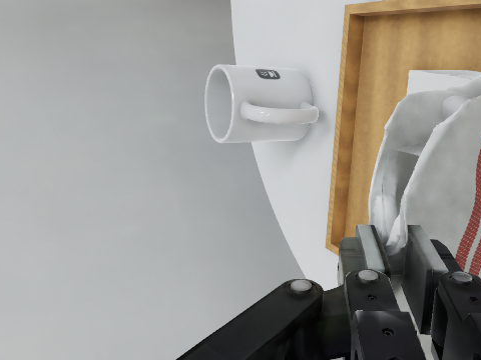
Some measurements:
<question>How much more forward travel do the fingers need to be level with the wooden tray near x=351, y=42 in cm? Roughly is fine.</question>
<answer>27 centimetres from the fingertips.</answer>
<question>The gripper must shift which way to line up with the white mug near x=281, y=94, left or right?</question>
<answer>left</answer>
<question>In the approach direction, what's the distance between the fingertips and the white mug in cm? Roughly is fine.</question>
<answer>About 33 centimetres along the axis.</answer>
